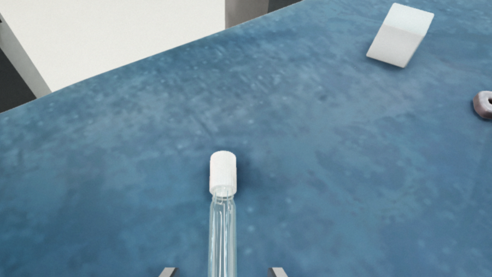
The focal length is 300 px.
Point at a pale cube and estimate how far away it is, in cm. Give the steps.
Pixel: (391, 45)
Endpoints: (381, 25), (419, 45)
Span in the image = √((419 - 381)² + (45 - 25)²) = 43 px
Actual span ≈ 3.7 cm
Depth = focal length × actual span / span in the image = 300 × 3.7 / 43 = 25.8 cm
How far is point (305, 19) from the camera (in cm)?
32.6
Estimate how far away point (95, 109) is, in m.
0.258
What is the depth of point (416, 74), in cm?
28.2
